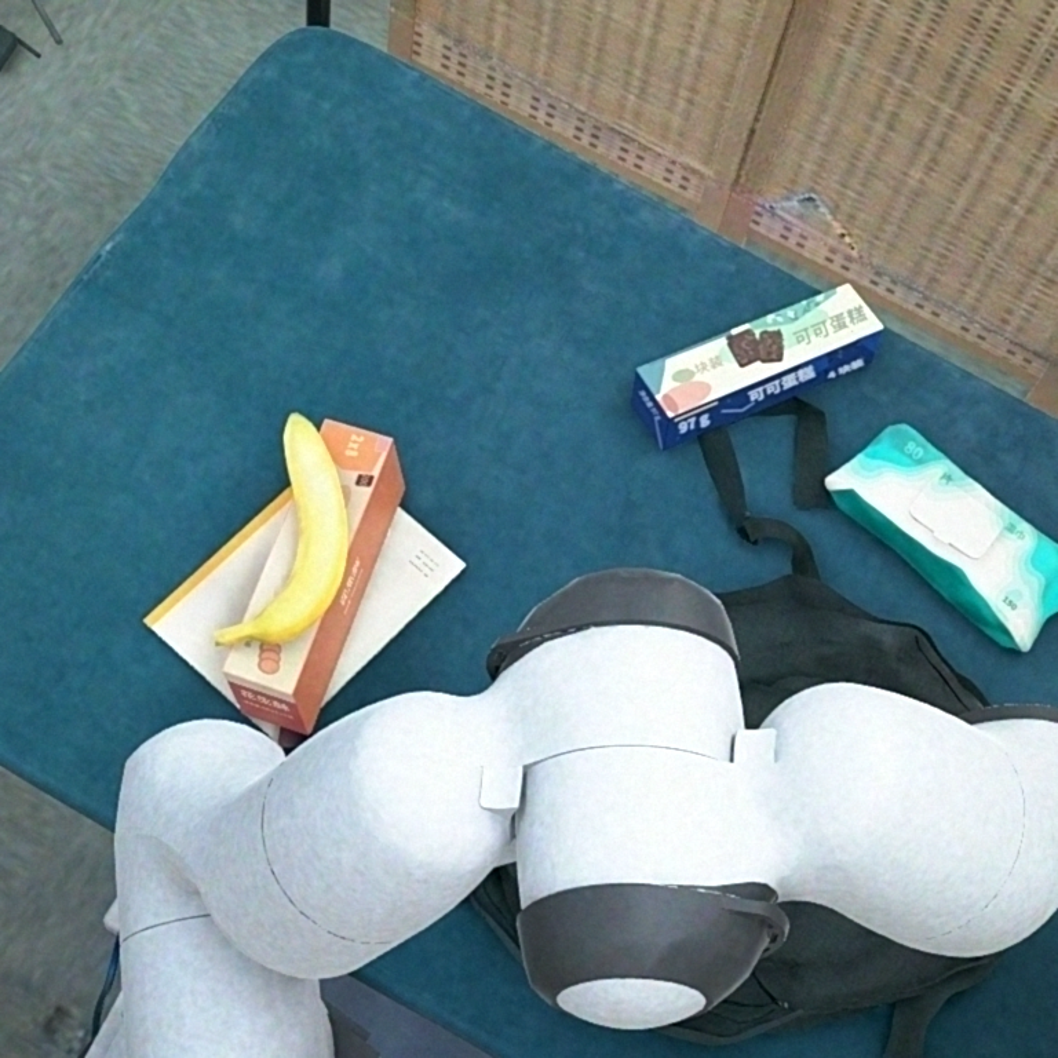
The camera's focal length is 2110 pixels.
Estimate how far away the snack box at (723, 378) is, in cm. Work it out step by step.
Real span ≈ 21.7 cm
Edges: (638, 414), (873, 315)
Span in the image = √((873 − 638)² + (414 − 315)²) = 255 px
Depth = focal length × real span ÷ span in the image = 2110 × 21.7 ÷ 255 = 179.6 cm
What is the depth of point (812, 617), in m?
1.683
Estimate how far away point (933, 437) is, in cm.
178.2
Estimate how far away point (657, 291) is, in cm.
181.6
